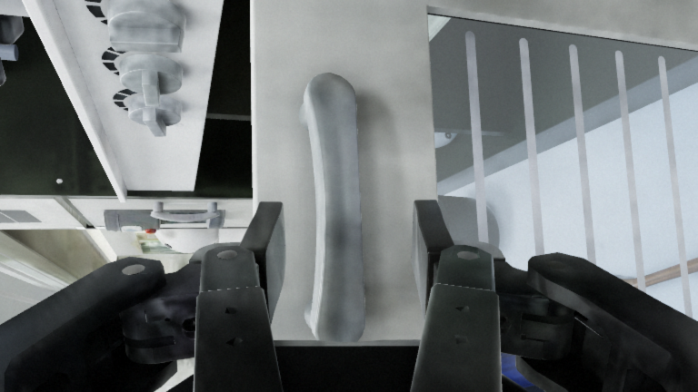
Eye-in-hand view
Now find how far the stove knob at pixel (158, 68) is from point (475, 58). about 21.6 cm
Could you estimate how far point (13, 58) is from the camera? about 58.8 cm
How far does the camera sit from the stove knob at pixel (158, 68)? about 34.5 cm
